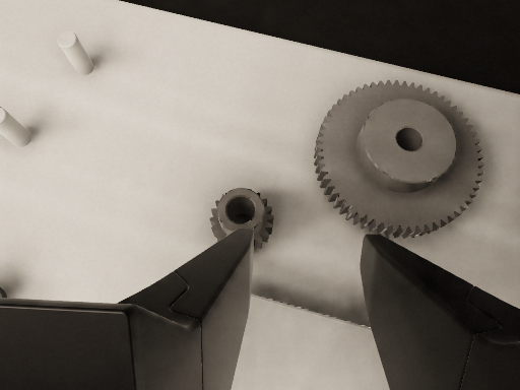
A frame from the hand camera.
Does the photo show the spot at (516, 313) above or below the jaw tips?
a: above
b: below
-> b
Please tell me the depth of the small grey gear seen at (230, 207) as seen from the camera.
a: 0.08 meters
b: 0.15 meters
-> b
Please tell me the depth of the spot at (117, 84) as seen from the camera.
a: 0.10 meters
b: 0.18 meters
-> b
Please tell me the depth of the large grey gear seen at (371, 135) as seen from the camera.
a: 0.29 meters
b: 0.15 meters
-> b
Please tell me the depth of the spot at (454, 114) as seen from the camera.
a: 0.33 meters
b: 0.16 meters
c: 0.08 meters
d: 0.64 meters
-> b
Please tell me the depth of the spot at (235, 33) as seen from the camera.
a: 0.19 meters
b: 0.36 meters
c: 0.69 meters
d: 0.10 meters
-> a
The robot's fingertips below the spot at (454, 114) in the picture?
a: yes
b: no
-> a
